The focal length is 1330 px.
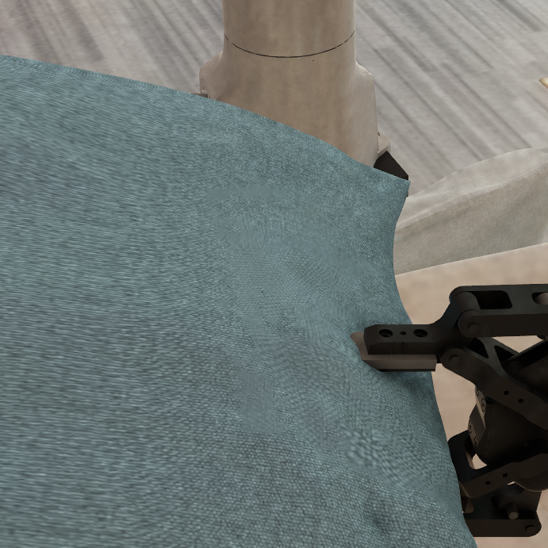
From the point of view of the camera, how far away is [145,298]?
586mm

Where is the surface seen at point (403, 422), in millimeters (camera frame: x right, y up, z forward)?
(57, -65, 583)

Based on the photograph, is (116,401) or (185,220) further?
(185,220)

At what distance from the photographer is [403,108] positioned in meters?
2.155

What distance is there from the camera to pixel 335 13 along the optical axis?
3.484 feet

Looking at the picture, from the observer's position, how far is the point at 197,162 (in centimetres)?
68.0

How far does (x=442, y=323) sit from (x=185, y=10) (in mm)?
1957

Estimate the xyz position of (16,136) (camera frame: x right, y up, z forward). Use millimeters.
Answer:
(-125, 66, 647)

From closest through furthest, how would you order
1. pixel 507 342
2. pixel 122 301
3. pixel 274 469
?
pixel 274 469, pixel 122 301, pixel 507 342

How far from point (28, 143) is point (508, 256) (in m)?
0.631

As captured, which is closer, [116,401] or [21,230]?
[116,401]

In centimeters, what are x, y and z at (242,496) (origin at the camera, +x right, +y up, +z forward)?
(-1.3, -8.9, 53.1)

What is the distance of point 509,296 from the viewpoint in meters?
0.598

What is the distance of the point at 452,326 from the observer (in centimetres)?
59.3

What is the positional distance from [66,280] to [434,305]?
1.844 feet

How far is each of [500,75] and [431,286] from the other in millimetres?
1178

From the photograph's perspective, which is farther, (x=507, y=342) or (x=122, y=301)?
(x=507, y=342)

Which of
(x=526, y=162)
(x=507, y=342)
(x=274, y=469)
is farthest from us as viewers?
(x=526, y=162)

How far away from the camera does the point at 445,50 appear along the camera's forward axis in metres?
2.311

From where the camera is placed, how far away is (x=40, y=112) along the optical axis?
0.666 meters

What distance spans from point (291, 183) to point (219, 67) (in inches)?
18.44

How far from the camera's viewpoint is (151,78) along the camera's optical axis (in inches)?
89.38

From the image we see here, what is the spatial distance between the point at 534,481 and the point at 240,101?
54.9cm
